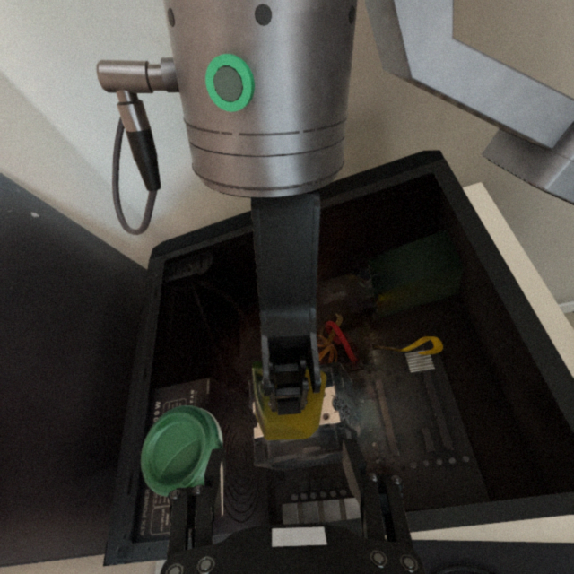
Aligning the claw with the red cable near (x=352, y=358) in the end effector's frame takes 0.10m right and 0.05m down.
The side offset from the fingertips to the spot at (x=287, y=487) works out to 0.01m right.
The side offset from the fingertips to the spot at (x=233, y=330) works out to 0.07m left.
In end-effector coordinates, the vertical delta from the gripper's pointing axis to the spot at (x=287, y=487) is 0.20m down.
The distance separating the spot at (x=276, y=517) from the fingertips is 0.29m.
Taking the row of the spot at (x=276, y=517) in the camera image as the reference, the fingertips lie above it.
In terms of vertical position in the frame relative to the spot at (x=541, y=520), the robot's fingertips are further up.
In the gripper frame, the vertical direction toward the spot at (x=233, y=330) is down.
